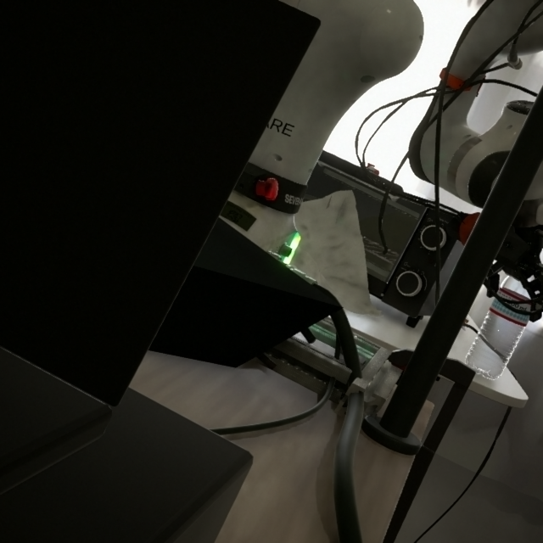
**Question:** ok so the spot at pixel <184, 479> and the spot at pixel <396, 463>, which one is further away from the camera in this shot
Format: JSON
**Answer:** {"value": "spot at pixel <396, 463>"}

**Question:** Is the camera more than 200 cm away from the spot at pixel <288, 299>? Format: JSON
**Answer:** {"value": false}

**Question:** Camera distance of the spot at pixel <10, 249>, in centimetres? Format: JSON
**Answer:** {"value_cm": 55.9}

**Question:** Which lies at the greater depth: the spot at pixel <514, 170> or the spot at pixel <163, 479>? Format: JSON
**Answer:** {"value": "spot at pixel <514, 170>"}

